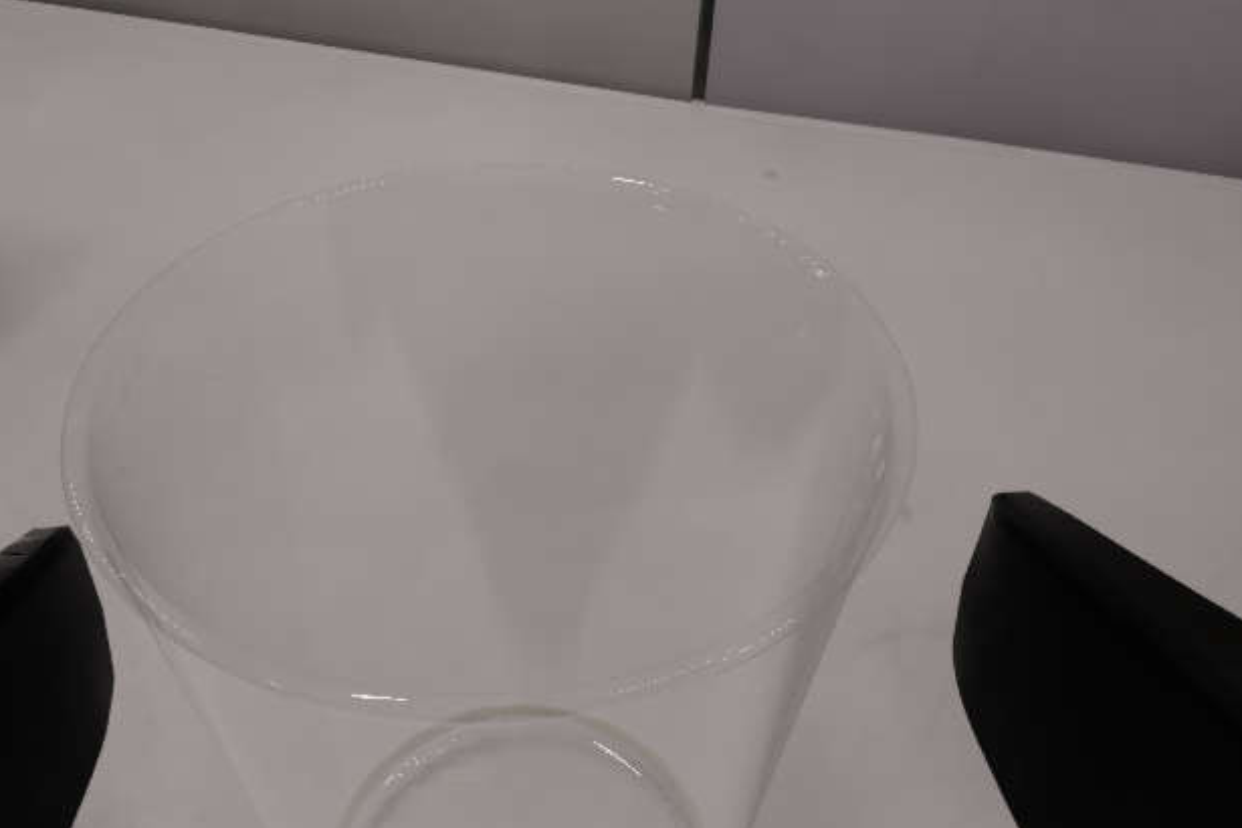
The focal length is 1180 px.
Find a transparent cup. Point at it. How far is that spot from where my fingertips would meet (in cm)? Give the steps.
Where the fingertips would meet: pixel (539, 589), depth ≈ 12.3 cm
Transparent cup: pixel (392, 499), depth ≈ 15.6 cm
Ahead = object depth − fingertip depth = 15.6 − 12.3 = 3.3 cm
Right of the fingertips ≈ -2.0 cm
Down from the fingertips ≈ -0.7 cm
Total distance = √(ahead² + right² + down²) = √(3.3² + (-2.0)² + (-0.7)²) = 3.9 cm
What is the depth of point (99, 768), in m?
0.18
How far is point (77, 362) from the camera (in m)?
0.26
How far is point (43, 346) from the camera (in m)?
0.27
